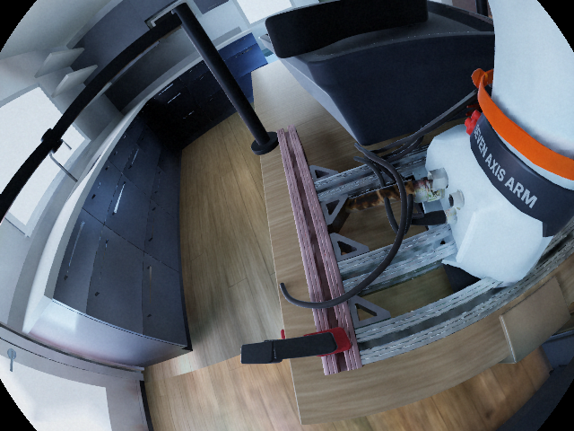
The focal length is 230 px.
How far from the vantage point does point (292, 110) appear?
54.1 centimetres

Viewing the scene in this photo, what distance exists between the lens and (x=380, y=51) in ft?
0.55

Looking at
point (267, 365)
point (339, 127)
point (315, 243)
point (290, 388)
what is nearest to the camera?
point (315, 243)

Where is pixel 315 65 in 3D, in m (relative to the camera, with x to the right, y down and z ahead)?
(0.027, -0.146, 0.186)

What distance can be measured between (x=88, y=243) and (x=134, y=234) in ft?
1.22

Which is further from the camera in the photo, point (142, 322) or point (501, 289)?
point (142, 322)

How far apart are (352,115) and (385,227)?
151mm

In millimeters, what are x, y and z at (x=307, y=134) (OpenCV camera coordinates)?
(43, -172, 459)

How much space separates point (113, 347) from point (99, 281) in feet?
1.42

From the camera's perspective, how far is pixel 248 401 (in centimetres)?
83.6

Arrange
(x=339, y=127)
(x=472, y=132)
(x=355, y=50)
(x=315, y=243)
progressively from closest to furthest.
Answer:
(x=472, y=132) → (x=355, y=50) → (x=315, y=243) → (x=339, y=127)

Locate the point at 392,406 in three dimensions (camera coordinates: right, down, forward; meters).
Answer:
(0.111, 0.201, 0.162)

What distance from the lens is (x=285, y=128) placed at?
0.50m

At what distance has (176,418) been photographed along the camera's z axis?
857 mm

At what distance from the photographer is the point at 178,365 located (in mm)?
1079

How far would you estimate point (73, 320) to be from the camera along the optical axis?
22.27 inches

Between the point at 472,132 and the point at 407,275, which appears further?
the point at 407,275

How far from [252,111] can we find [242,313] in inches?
41.72

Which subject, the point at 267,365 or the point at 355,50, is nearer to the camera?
the point at 355,50

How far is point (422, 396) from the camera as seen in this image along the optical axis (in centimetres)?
15.4

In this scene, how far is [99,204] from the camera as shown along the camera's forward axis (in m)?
0.94

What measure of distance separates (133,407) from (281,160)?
171.4 cm

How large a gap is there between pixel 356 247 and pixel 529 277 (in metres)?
0.21
